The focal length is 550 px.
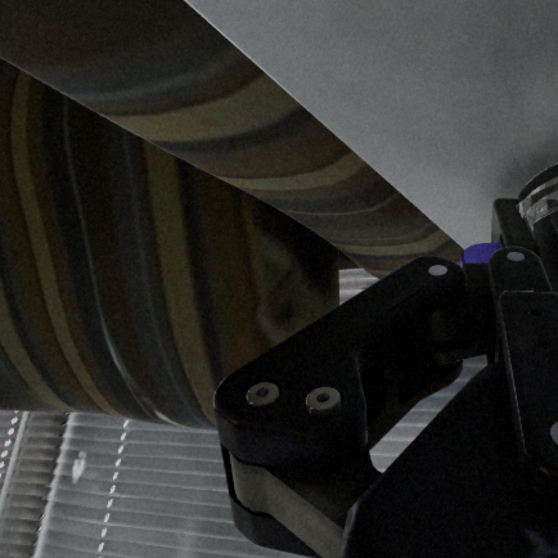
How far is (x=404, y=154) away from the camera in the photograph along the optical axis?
14.4 cm

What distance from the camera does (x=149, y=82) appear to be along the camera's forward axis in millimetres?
215

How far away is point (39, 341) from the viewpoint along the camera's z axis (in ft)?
1.807

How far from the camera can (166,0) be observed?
0.573 feet

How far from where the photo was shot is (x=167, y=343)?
17.89 inches

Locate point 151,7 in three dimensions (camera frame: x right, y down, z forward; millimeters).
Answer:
(-39, -88, 175)

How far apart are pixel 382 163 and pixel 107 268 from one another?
1.172 feet

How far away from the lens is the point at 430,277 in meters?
0.114

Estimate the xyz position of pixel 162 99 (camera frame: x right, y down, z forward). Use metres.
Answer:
(-0.044, -0.074, 0.227)

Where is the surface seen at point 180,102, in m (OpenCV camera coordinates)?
(-0.037, -0.074, 0.226)

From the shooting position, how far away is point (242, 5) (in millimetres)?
94

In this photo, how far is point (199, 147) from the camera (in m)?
0.268

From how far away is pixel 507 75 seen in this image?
0.101m

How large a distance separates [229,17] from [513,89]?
0.197 ft

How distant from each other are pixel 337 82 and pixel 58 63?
14.1 cm
